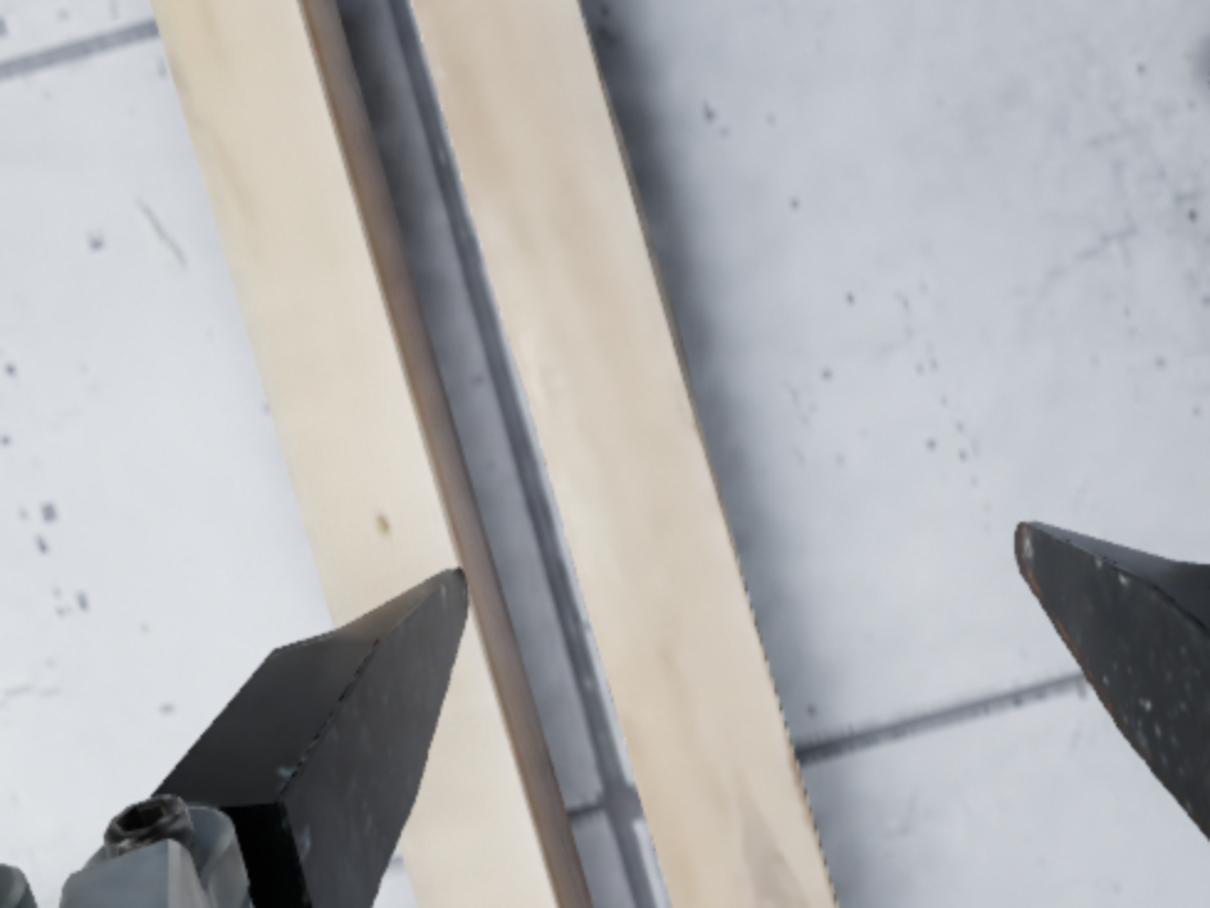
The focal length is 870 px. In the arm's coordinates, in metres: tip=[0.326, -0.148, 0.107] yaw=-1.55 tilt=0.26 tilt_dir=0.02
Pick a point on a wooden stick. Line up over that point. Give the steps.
Wooden stick: pixel (748, 847)
Going straight down, the gripper lands at: (724, 514)
Gap right in the image ~ 0.000 m
Gap up in the image ~ -0.066 m
Image right, in the arm's axes = (cos(yaw), sin(yaw)) = (cos(-1.55), sin(-1.55)) = (0.021, -1.000)
Image up, in the arm's axes = (-sin(yaw), cos(yaw)) = (1.000, 0.021)
Move = gap right * image right + gap up * image up = 0.000 * (0.021, -1.000) + (-0.066) * (1.000, 0.021) = (-0.066, -0.001) m
New position = tip + move = (0.326, -0.148) + (-0.066, -0.001) = (0.260, -0.149) m
Length of the move = sqrt((-0.066)**2 + (-0.001)**2) = 0.066 m
Lined up before the move (within 0.02 m)? 0.066 >= 0.02, so no
